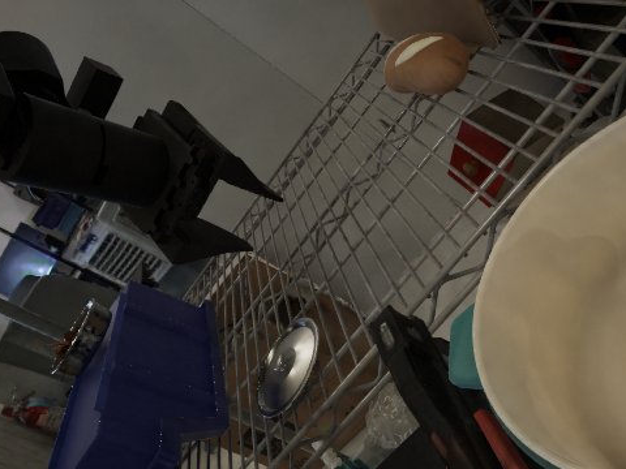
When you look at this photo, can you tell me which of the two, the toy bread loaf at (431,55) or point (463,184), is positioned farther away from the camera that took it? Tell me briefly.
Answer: Point (463,184), it's more distant.
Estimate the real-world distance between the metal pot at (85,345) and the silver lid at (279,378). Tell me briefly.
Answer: roughly 25.1cm
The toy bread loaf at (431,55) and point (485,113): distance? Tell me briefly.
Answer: Looks like 27.8cm.
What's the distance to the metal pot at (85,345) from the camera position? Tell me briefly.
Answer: 61.3cm from the camera.
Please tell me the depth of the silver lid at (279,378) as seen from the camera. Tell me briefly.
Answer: 50.6cm from the camera.
